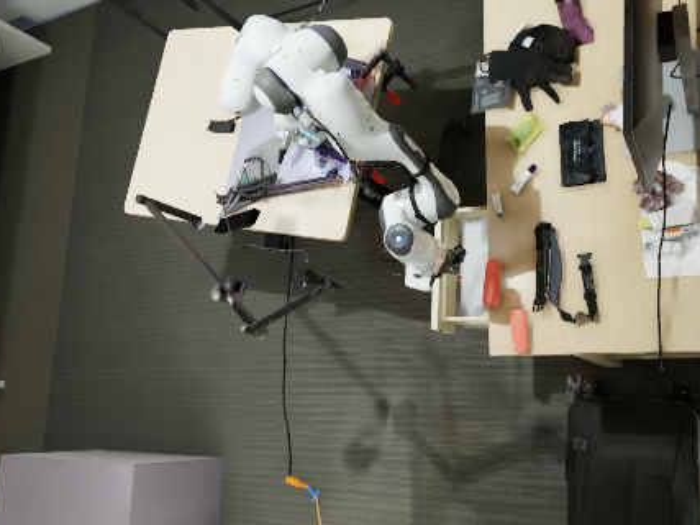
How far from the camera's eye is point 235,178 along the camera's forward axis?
2.14m

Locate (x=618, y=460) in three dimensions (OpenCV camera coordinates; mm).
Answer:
(801, 589, 1974)

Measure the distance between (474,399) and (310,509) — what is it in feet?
2.71

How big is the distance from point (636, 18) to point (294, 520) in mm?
2278

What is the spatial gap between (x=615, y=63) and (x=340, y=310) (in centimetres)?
153.1

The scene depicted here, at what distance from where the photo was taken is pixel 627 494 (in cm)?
194.5

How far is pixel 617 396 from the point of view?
2.21m

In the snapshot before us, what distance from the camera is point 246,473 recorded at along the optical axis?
290.0 centimetres

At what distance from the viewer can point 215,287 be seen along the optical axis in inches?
69.42

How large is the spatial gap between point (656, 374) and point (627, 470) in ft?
1.22

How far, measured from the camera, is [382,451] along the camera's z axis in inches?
102.41

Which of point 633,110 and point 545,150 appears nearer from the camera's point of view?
point 633,110

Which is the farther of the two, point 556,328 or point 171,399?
point 171,399

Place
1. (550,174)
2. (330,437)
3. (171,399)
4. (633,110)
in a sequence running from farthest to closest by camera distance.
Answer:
(171,399) > (330,437) > (550,174) > (633,110)

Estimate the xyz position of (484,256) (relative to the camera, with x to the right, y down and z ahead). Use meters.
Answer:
(0.396, -0.017, 1.965)

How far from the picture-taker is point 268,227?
204.6 cm

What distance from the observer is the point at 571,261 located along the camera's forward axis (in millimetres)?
1625
